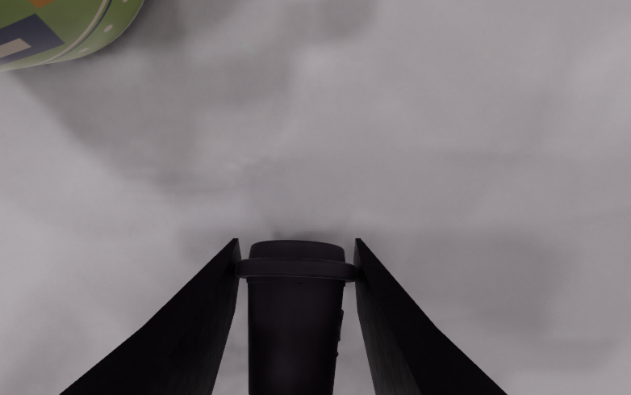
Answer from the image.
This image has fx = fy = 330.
Using depth, how far is the point at (x=129, y=383) from the small dark container at (x=291, y=329), in cm? Answer in a sentence.
My estimate is 3.8 centimetres.
Say which is nearer to the lens: the point at (x=129, y=383) or the small dark container at (x=291, y=329). Answer in a sentence.
Pretty sure it's the point at (x=129, y=383).
dist the point at (x=264, y=368) to the point at (x=445, y=380), in cm? Answer in a sentence.
I'd say 4.6 centimetres.
What is the distance between the point at (x=141, y=78) and the point at (x=73, y=181), measured point to point, in cm? Tell me briefly.
Best guess: 4.8 centimetres.
From the camera, how far is the point at (x=28, y=81), in cm? Tell me briefly.
Around 10.5 centimetres.
Say the depth of the point at (x=264, y=368). Measure in cm. Tell me briefly.
Approximately 8.6 centimetres.
What distance separates the point at (x=73, y=181) from the camera, in cm? Answer in a sentence.
The depth is 11.9 centimetres.
